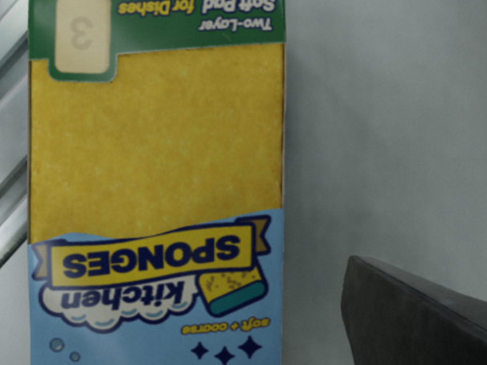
[request] How far should the end effector advance along its axis to be level with the surface at (x=279, y=241)? In meters, please.
[reply] 0.036
[request] How far should the end effector advance along its axis to be level with the surface at (x=126, y=338)? In meters, please.
[reply] 0.017
[request] How far should the end effector advance along its axis to be level with the surface at (x=299, y=213)? In meters, please.
[reply] 0.086
[request] lateral offset of the surface at (x=299, y=213) from the gripper fingers? In meters, please.
[reply] right: 0.049
